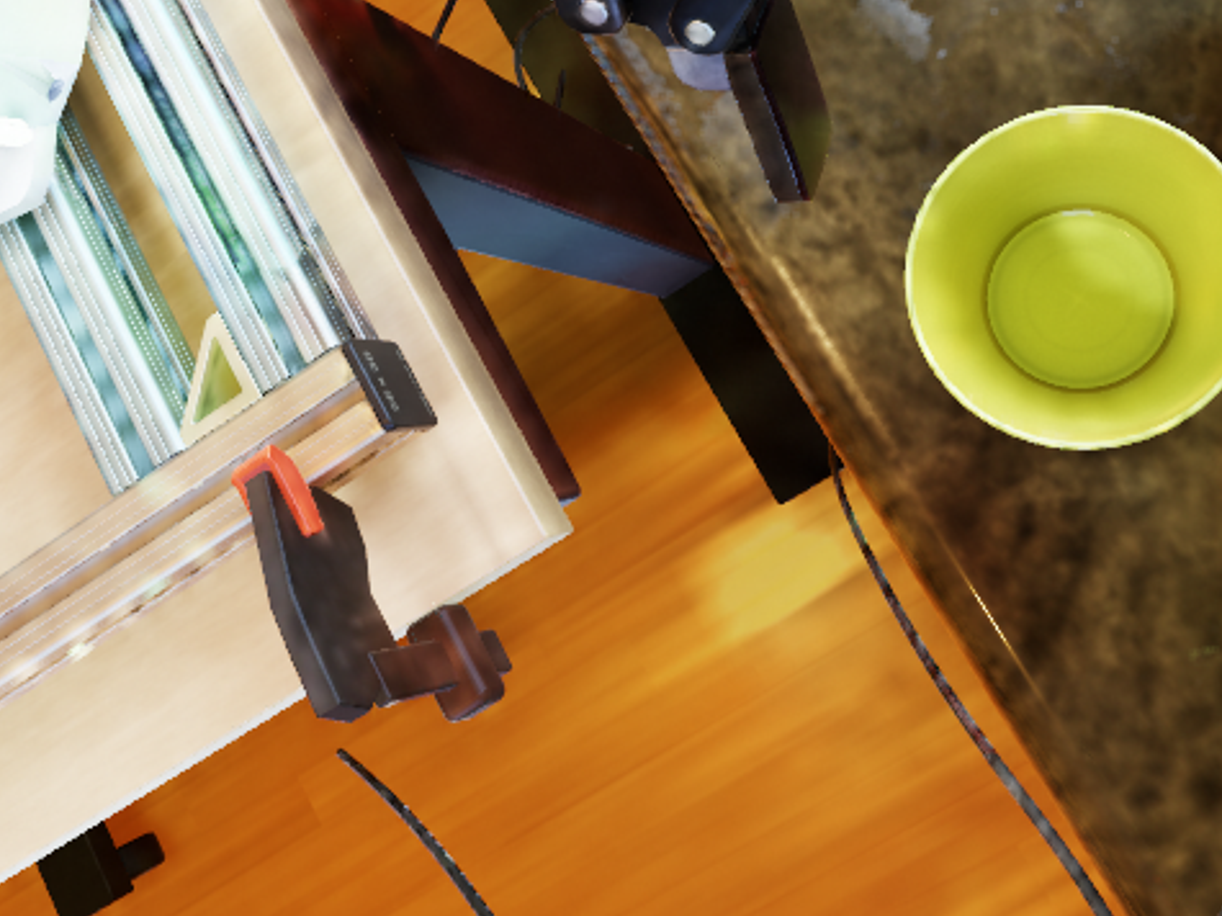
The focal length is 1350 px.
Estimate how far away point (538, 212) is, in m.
0.85
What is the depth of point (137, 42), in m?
0.55
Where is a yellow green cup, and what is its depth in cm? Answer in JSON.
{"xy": [1063, 317], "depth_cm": 38.1}
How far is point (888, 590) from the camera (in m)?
0.75
